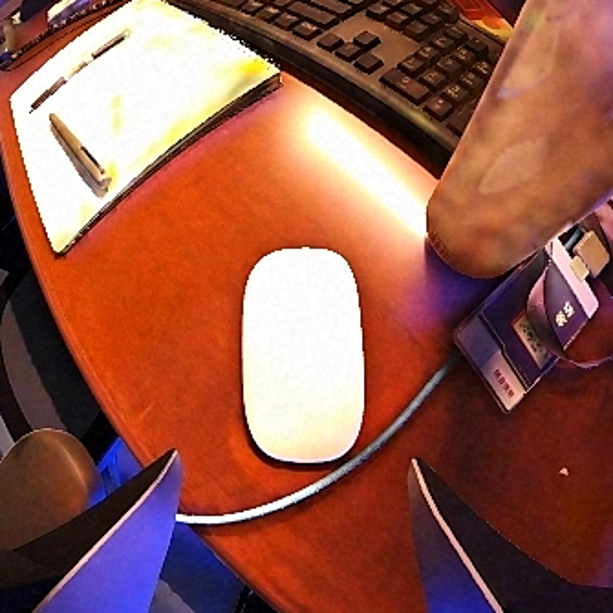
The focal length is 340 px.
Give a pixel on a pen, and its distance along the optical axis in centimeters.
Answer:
(92,165), 19.9 centimeters

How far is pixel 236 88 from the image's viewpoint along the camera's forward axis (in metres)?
0.21

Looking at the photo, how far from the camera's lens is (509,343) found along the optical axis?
168 mm

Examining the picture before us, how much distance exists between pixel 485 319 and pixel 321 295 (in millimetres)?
91

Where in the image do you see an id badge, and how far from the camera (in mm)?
[509,379], 165 mm

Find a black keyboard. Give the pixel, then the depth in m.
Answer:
[410, 35], 0.196 m

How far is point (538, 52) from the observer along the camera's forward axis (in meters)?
0.06

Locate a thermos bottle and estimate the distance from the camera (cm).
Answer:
(531, 139), 8.0 cm

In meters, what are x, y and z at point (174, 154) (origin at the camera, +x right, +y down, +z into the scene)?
(-0.094, -0.107, 0.216)

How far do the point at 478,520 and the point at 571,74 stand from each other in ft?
0.37

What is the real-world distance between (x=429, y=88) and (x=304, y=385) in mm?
203

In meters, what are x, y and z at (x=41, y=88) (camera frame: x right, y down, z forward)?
(-0.303, -0.245, 0.253)

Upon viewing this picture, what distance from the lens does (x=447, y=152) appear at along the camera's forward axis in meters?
0.18

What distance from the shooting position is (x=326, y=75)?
8.37 inches

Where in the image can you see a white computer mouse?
(290, 423)

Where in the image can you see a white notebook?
(110, 99)

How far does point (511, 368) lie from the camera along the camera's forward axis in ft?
0.55

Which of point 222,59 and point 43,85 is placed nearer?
point 222,59

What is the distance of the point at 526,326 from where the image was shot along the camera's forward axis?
6.67 inches

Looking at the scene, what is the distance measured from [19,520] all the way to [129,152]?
0.37 meters

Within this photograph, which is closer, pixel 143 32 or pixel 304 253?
pixel 304 253

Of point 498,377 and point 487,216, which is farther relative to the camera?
point 498,377

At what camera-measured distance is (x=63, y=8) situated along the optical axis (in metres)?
0.29
